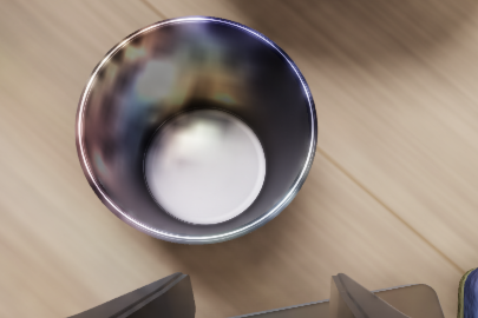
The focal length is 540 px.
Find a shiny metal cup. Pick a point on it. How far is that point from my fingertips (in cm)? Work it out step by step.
Where the fingertips would meet: pixel (261, 289), depth ≈ 10.8 cm
Shiny metal cup: pixel (164, 143), depth ≈ 21.7 cm
Ahead = object depth − fingertip depth = 21.7 − 10.8 = 10.9 cm
Right of the fingertips ≈ -4.6 cm
Down from the fingertips ≈ -3.4 cm
Straight-line distance = √(ahead² + right² + down²) = √(10.9² + (-4.6)² + (-3.4)²) = 12.3 cm
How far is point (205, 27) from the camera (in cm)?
17.5
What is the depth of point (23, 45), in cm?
22.2
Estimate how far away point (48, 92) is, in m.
0.219
